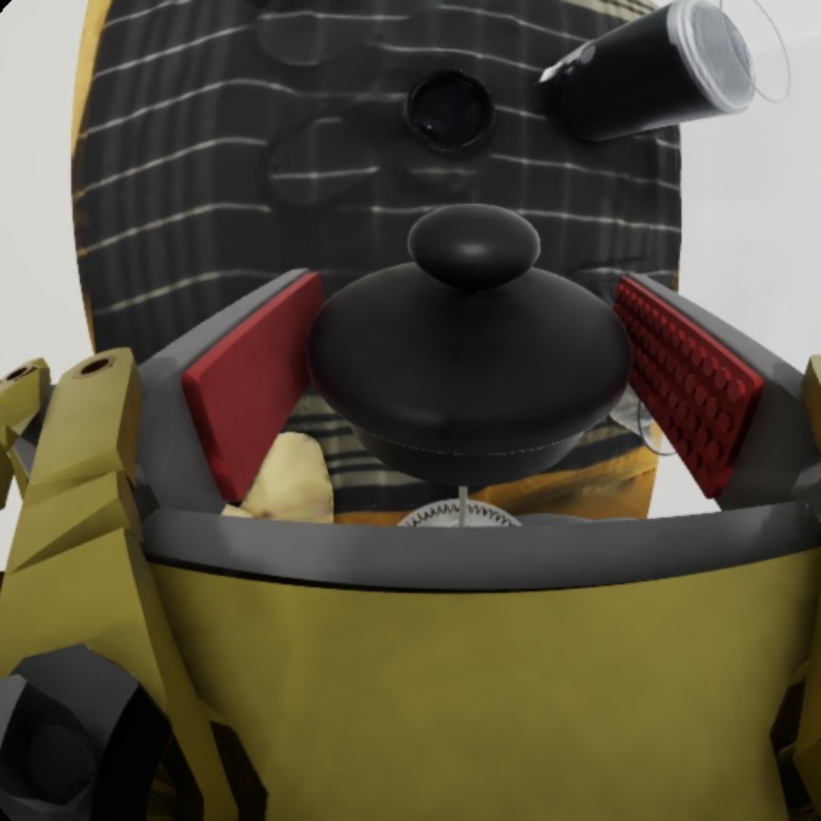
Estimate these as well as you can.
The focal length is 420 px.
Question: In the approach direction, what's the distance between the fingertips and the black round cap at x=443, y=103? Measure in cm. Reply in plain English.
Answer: Counting only the direction the gripper points, the black round cap at x=443, y=103 is ahead of the jaw tips by 20.3 centimeters.

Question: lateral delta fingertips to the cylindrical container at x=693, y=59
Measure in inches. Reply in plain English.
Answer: Compared with the fingertips, the cylindrical container at x=693, y=59 sits off to the side by 4.6 inches to the right.

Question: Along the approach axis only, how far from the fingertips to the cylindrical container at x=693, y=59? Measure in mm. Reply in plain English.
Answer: Looking down the gripper's axis, the fingertips are behind the cylindrical container at x=693, y=59 by 107 millimeters.

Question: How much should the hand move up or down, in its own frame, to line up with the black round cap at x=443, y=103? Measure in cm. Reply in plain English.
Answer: The up/down move of the end effector in its own frame that lines it up with the black round cap at x=443, y=103 is 8.8 centimeters up.

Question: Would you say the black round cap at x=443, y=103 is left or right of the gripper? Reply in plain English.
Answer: Compared with the jaws, the black round cap at x=443, y=103 is off to the left.

